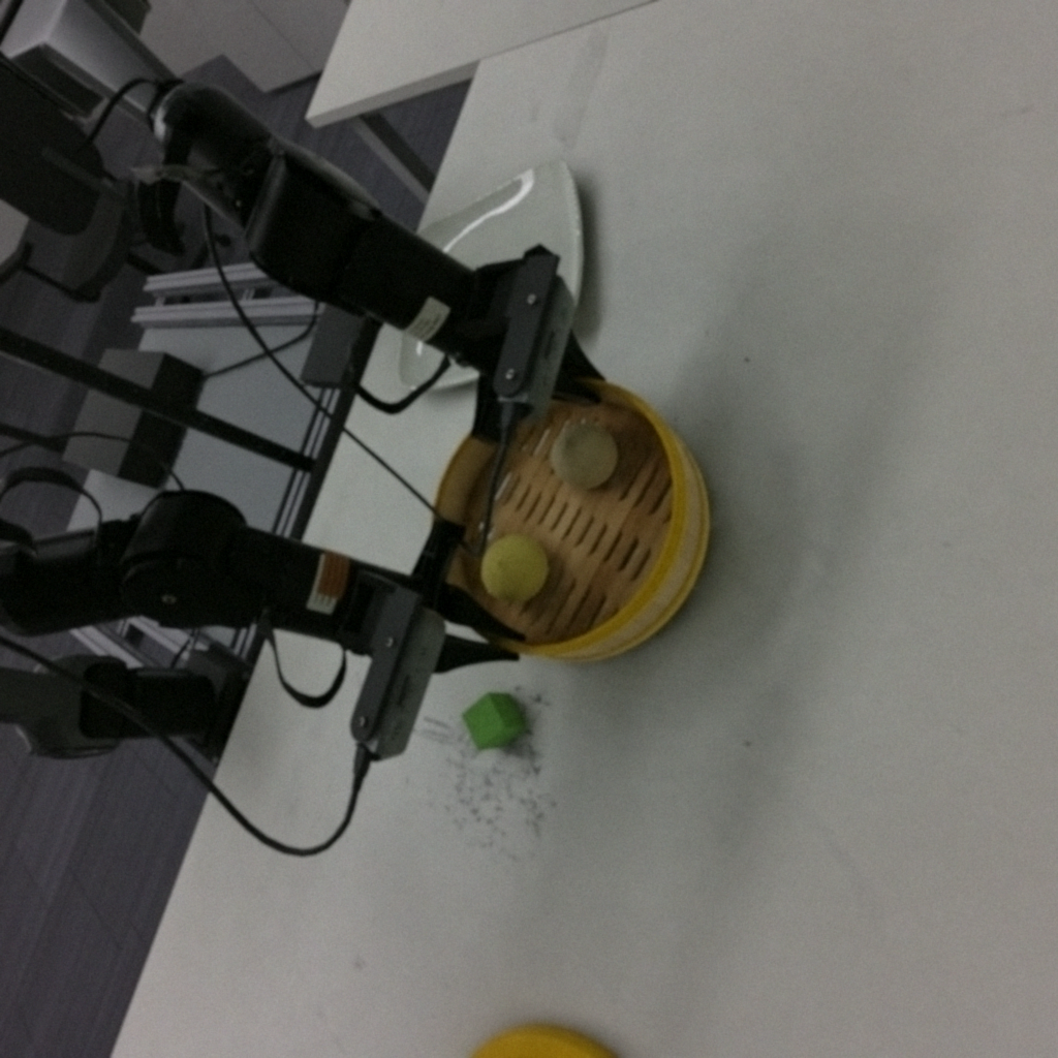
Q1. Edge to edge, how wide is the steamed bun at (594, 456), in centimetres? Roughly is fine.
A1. roughly 5 centimetres

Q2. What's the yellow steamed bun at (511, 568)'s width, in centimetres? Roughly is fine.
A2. roughly 5 centimetres

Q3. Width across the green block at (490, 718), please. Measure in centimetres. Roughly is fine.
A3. roughly 5 centimetres

